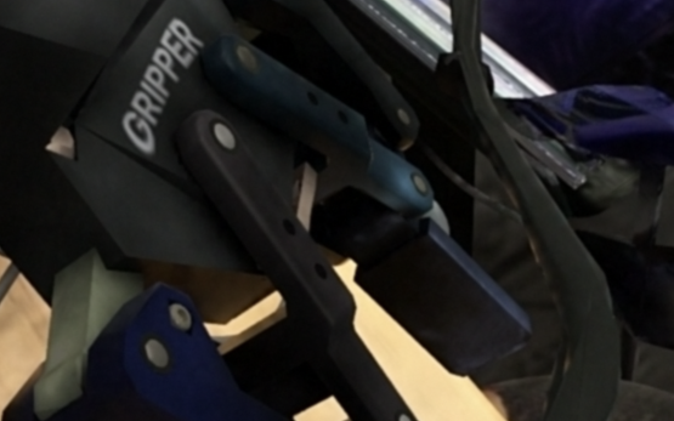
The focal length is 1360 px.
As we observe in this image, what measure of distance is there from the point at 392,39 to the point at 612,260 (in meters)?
0.18

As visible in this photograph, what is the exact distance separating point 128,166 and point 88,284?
2.2cm

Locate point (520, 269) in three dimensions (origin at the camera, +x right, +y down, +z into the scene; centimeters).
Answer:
(23.7, 7.7, 175.7)

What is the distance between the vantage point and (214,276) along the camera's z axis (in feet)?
0.73

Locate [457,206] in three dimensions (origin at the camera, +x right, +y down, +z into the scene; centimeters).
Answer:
(10.2, -0.3, 115.2)

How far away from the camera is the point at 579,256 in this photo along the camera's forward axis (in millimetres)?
146

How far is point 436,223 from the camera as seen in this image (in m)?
0.29

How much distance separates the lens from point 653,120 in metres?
0.66

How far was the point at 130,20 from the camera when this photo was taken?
0.20 m

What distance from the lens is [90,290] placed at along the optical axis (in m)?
0.20

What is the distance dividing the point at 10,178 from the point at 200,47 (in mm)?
56

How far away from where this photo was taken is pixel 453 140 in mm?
1079

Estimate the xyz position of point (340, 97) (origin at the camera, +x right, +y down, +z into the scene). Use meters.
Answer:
(0.001, -0.025, 0.303)

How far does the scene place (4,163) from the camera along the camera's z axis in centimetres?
20.1

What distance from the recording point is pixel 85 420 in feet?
0.61
